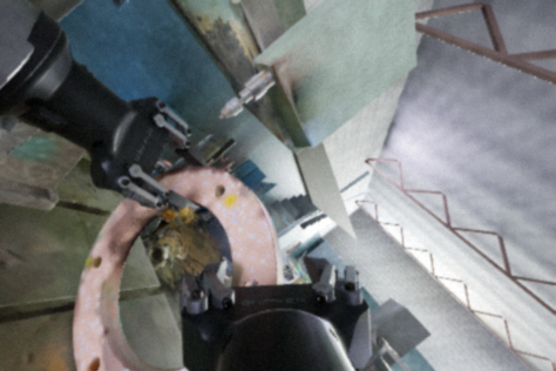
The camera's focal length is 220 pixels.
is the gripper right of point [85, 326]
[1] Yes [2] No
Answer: [1]
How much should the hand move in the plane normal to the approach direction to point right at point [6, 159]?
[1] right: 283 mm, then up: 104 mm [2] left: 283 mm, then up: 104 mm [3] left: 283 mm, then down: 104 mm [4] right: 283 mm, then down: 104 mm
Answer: [2]
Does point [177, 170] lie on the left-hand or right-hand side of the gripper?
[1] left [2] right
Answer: [1]
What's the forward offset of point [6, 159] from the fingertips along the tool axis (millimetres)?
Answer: 17 mm
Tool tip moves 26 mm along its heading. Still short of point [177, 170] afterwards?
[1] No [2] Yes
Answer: [2]
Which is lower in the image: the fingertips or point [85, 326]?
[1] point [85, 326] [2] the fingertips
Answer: [1]
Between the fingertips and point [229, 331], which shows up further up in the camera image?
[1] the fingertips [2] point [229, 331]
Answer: [1]
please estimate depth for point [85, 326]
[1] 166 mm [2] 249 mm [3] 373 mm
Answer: [2]
